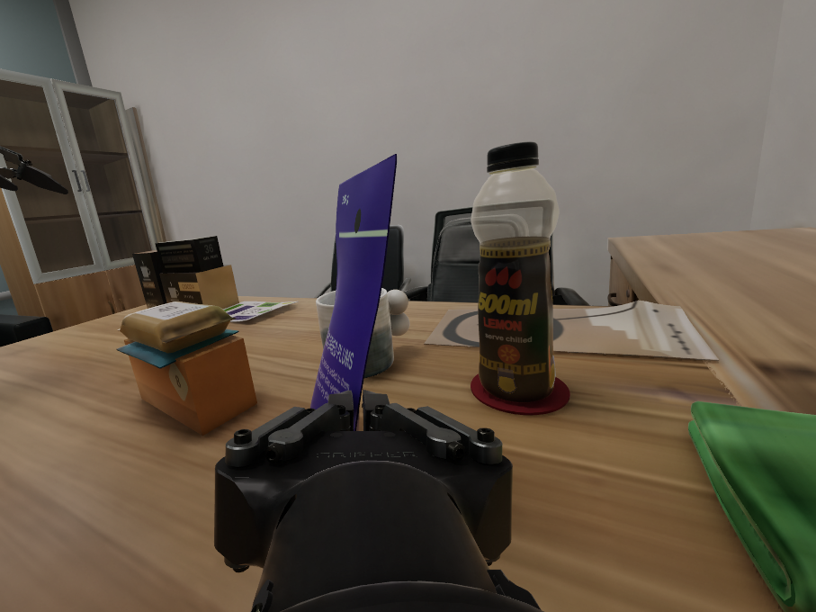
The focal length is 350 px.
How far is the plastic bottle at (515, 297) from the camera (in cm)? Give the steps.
Real size ~ 21.4 cm
Endpoints: (515, 159), (515, 402)
Apparent size = 402 - 159 = 243 px
Distance from the camera = focal length * real size / apparent size = 350 * 21.4 / 243 = 30.8 cm
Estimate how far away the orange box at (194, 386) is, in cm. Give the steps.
Real size ~ 8.2 cm
Endpoints: (187, 353), (204, 434)
Apparent size = sqrt((204 - 187)**2 + (434 - 353)**2) = 83 px
Distance from the camera = focal length * real size / apparent size = 350 * 8.2 / 83 = 34.6 cm
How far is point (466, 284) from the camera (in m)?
1.239
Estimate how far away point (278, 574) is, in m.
0.060
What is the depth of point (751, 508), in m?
0.181
